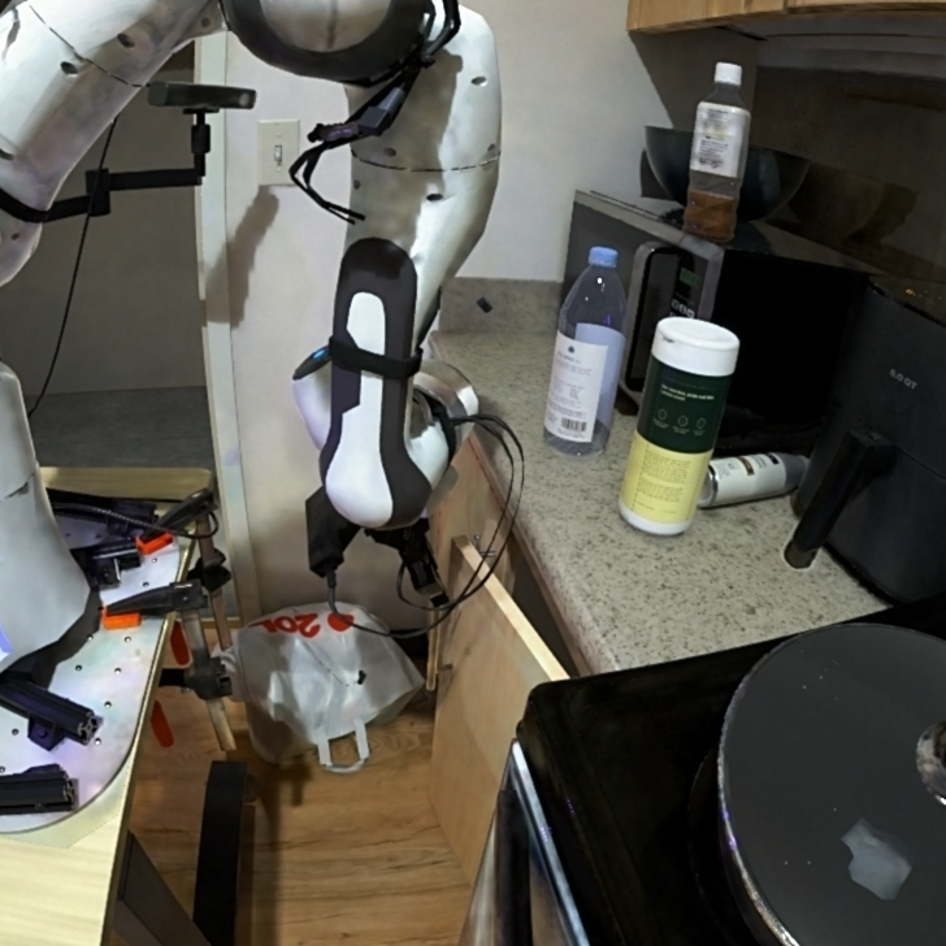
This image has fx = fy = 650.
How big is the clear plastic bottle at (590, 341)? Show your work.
Physical size ~ 23.3 cm
Edges: (573, 458), (602, 265)
Size in the image = sqrt((602 - 573)**2 + (458 - 265)**2) = 195 px
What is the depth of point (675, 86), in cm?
102.4
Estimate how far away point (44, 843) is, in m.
0.357
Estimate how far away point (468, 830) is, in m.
0.939
